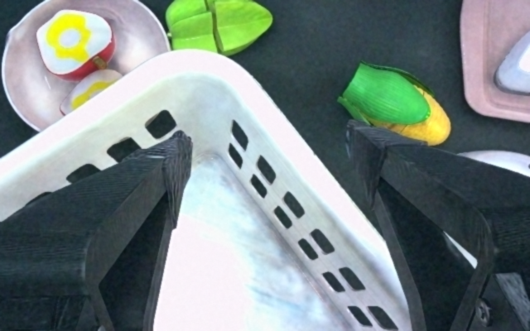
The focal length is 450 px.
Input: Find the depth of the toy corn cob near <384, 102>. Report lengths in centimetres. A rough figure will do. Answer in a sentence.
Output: The toy corn cob near <384, 102> has a depth from the camera of 30 centimetres.
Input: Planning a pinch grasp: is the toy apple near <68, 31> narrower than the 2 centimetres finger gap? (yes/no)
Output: No
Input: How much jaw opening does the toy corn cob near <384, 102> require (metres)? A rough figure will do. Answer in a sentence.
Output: The width across the toy corn cob near <384, 102> works out to 0.03 metres.
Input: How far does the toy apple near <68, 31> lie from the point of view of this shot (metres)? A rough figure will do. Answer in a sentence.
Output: The z-distance from the camera to the toy apple near <68, 31> is 0.32 metres.
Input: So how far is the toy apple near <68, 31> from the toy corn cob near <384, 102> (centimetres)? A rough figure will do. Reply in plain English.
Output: Straight-line distance, the toy apple near <68, 31> to the toy corn cob near <384, 102>: 23 centimetres.
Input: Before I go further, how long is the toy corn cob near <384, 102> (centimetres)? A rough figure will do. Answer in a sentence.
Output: Tip to tip, the toy corn cob near <384, 102> measures about 6 centimetres.
